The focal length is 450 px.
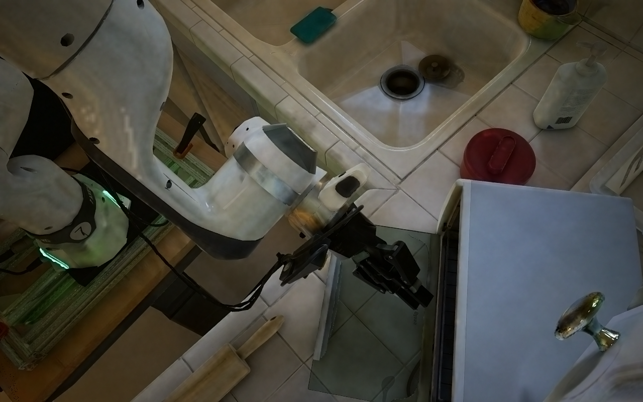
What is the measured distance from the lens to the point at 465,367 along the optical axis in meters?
0.508

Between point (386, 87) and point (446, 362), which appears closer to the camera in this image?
point (446, 362)

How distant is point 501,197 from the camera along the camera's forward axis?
59.4cm

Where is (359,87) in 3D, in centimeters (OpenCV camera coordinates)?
(10.0, -29.9, 119.3)

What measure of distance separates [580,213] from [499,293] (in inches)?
6.10

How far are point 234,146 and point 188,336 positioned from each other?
125.4 cm

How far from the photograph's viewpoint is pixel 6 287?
0.913 metres

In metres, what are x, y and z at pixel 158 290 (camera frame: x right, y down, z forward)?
(-0.343, 0.189, 0.950)

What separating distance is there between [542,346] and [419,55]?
2.966 feet

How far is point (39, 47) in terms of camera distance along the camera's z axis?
31.9 cm

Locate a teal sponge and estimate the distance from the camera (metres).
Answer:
(306, 28), 1.039 metres

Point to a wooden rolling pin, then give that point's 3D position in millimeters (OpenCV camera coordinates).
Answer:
[225,368], at (-141, 246, 666)

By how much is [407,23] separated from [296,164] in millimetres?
872

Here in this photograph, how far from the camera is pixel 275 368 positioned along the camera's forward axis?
71.4 cm

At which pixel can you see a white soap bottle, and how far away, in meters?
(567,106), 0.801 meters

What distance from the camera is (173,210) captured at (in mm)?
478

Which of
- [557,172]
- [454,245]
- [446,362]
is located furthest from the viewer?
[557,172]

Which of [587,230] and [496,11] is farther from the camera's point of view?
[496,11]

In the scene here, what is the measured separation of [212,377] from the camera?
2.168 feet

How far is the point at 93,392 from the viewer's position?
159.3 centimetres
